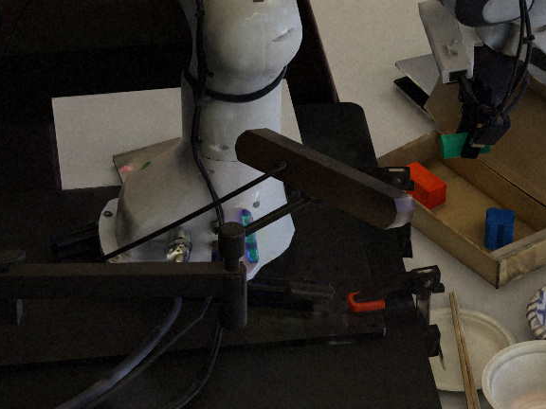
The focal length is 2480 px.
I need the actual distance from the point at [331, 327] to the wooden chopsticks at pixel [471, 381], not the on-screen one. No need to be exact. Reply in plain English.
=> Straight-line distance, the point at [331, 327] to the wooden chopsticks at pixel [471, 381]: 0.2 m.
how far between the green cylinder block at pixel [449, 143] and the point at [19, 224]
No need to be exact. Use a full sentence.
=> The point at [19, 224] lies at a distance from the green cylinder block at pixel [449, 143] of about 0.6 m.
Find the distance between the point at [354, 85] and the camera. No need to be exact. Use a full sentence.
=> The distance between the camera and the point at [354, 85] comes out to 3.4 m.
